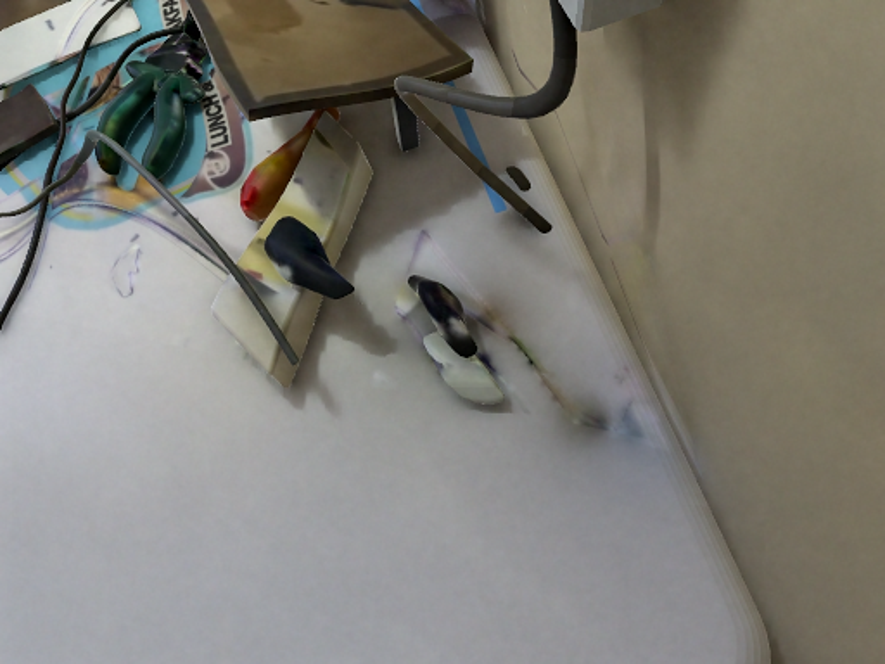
6.9 cm: is the small black tapered block located at (291,255) wider than that? Yes or no?
no
Estimate depth: the small black tapered block located at (291,255).
about 38.3 cm
Can you estimate how far the green needle nose pliers located at (173,75) is from the small black tapered block located at (291,255)?
about 22.9 cm
which of the small dark elongated block located at (453,324) and the green needle nose pliers located at (173,75) does the camera see from farther away
the green needle nose pliers
